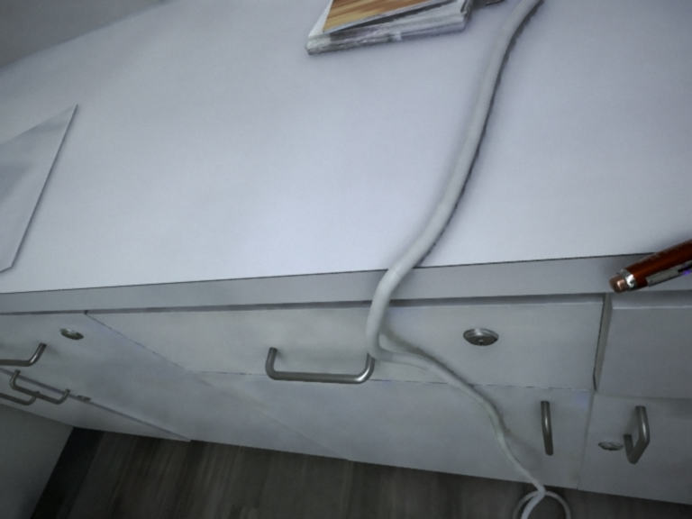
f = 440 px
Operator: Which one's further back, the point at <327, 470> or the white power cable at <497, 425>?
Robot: the point at <327, 470>
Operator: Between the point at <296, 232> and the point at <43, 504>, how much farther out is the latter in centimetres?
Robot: 93.1 cm
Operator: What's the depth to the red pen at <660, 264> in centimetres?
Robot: 19.7 cm
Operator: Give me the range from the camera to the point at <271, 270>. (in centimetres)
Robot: 30.4 cm
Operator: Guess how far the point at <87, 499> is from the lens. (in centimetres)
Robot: 130.5 cm
